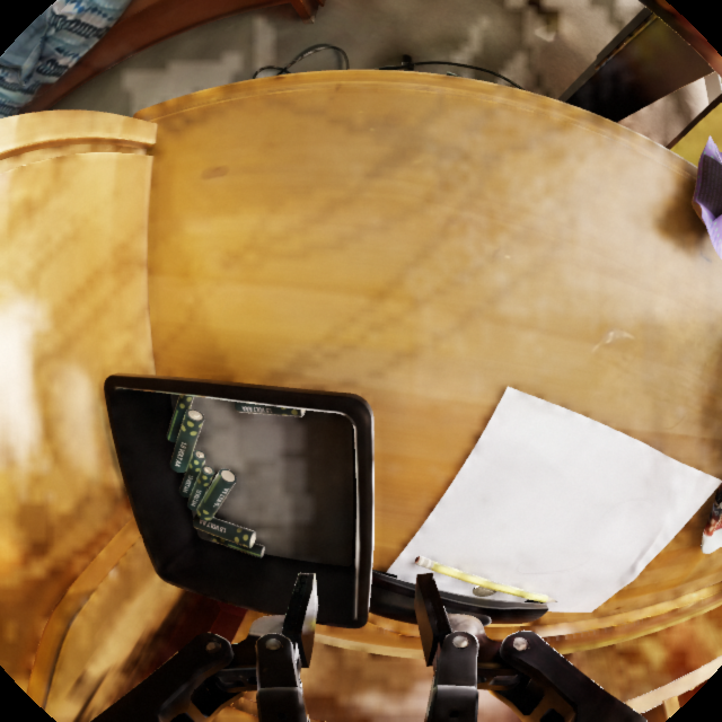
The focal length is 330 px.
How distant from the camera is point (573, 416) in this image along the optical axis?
0.169 meters

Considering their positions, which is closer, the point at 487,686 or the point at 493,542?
the point at 487,686

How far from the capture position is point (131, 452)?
172 millimetres

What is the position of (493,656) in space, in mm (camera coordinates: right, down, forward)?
(42, 92, 66)

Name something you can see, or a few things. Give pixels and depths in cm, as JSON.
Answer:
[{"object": "yellow pencil", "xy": [503, 587], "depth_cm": 22.3}, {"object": "small battery", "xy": [197, 493], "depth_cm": 20.5}]

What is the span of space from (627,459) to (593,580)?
164mm

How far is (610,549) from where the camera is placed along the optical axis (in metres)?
0.199

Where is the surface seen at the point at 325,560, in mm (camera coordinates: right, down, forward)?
(-27, 150, 213)

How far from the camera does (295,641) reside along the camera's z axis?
77 mm

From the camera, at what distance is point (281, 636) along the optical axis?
7.4 cm

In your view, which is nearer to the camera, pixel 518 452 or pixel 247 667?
pixel 247 667

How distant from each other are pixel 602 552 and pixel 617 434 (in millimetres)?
138

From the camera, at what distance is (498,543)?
211 mm

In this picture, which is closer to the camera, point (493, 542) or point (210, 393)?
point (210, 393)

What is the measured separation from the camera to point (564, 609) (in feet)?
0.778

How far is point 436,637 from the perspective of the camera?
0.078 meters

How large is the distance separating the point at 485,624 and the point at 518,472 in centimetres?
16.0

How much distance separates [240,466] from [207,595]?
110 mm
